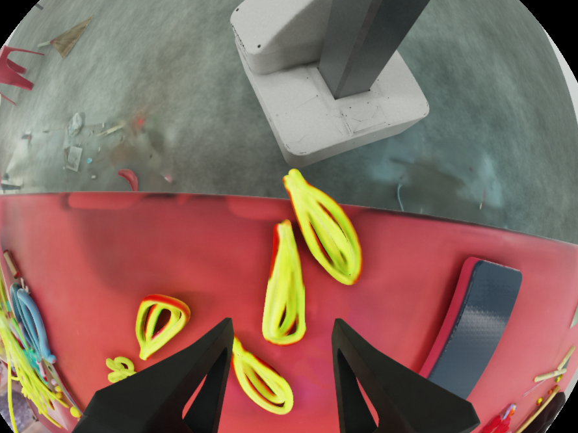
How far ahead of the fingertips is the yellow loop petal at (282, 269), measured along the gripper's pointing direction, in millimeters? approx. 27 mm
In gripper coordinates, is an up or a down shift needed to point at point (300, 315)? down
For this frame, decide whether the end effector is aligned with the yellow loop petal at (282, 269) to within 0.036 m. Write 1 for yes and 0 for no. 1
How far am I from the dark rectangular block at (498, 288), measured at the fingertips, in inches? approx. 6.4 in
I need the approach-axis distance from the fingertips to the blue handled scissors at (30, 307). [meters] approx. 0.008 m
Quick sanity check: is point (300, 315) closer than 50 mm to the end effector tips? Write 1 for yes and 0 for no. 1
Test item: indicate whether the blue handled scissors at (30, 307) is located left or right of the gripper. left
